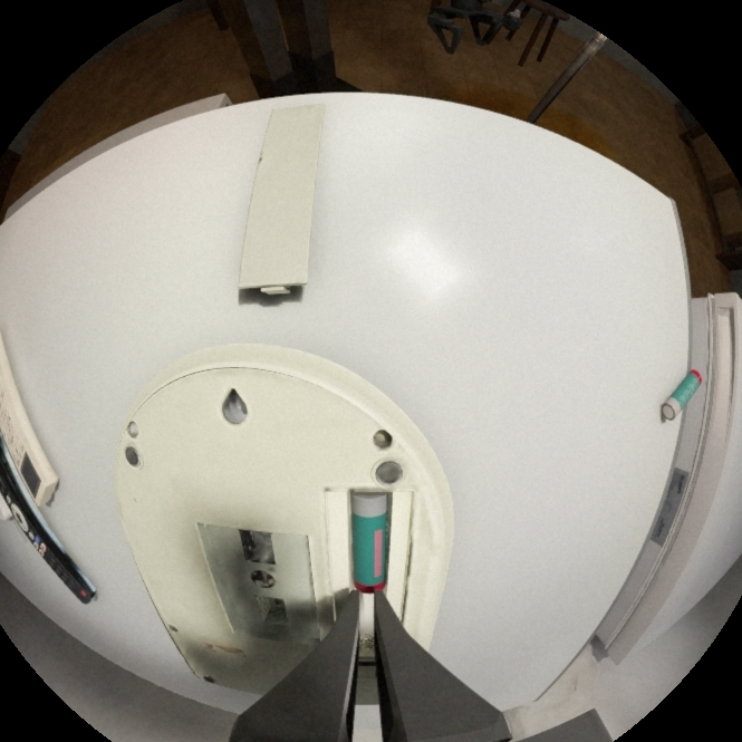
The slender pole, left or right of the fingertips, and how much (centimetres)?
right 15.4 cm
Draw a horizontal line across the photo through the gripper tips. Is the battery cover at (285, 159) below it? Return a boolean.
false
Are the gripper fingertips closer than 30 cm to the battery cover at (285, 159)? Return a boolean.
true
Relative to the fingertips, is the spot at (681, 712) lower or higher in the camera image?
lower
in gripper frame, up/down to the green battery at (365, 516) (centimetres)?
up 3.7 cm
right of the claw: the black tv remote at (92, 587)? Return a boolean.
false
